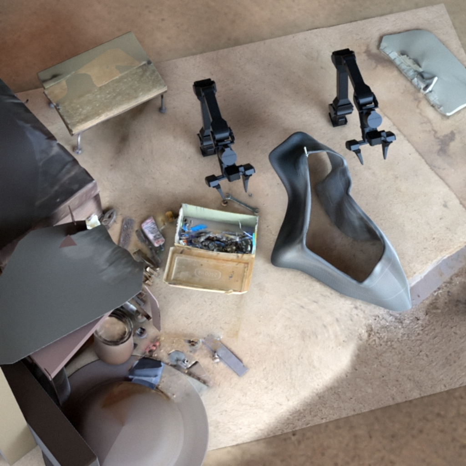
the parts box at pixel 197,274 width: 0.31 m.
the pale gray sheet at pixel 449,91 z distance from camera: 4.92 m.
